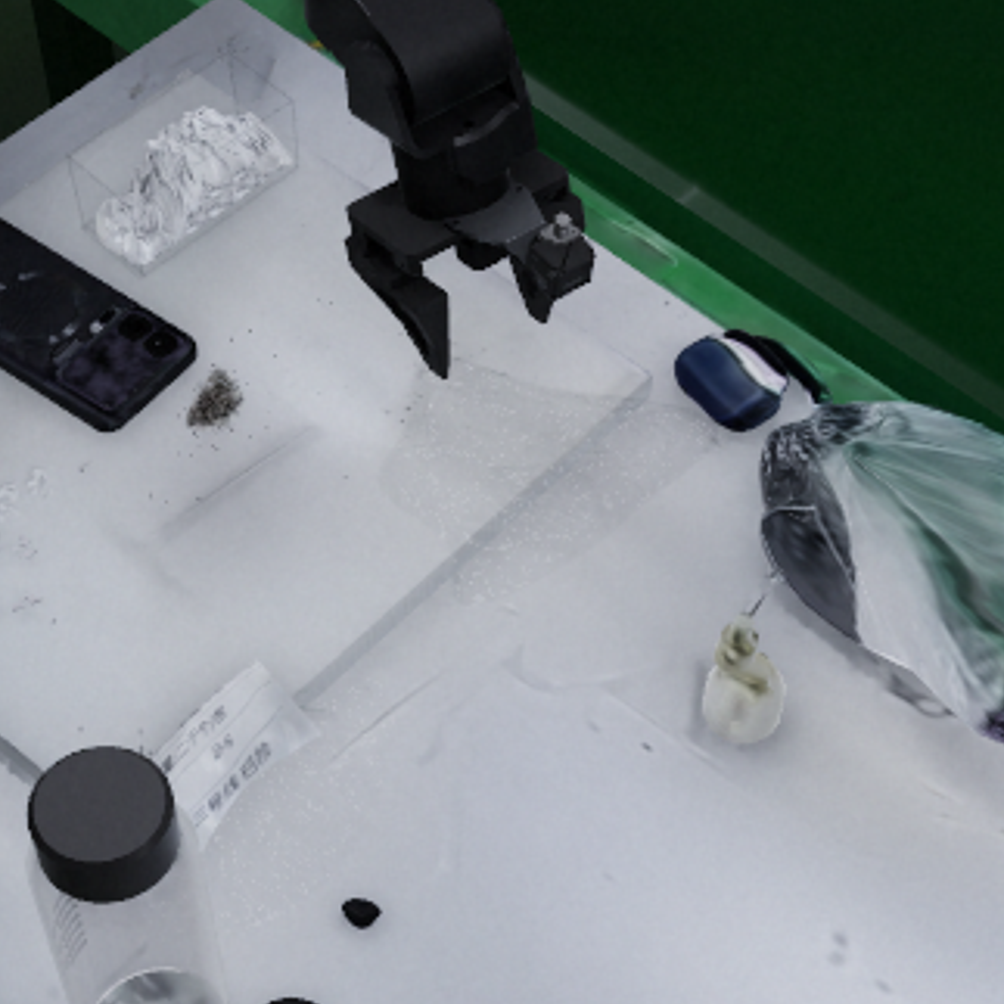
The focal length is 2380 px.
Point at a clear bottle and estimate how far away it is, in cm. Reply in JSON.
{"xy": [156, 999], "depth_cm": 102.8}
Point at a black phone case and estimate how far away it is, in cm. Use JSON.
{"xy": [101, 368], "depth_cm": 132.6}
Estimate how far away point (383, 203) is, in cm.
122.9
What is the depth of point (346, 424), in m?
1.33
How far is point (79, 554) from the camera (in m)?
1.27
